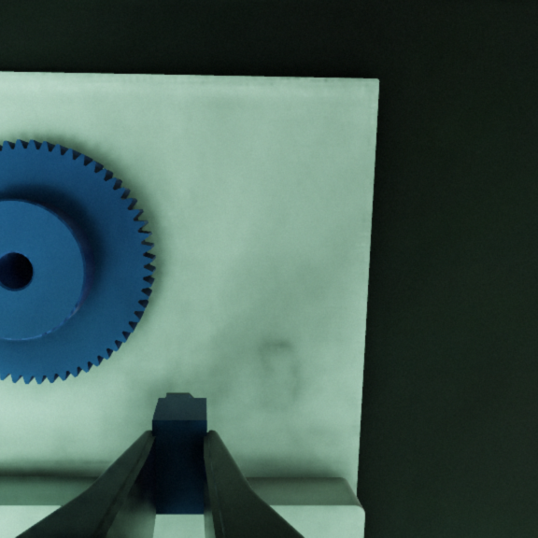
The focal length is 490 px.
1. Is the large blue gear at (74, 262) still farther away than 4 cm along the line the tool tip is pointing?
No.
2. Whether the large blue gear at (74, 262) is to the gripper's right.
No.
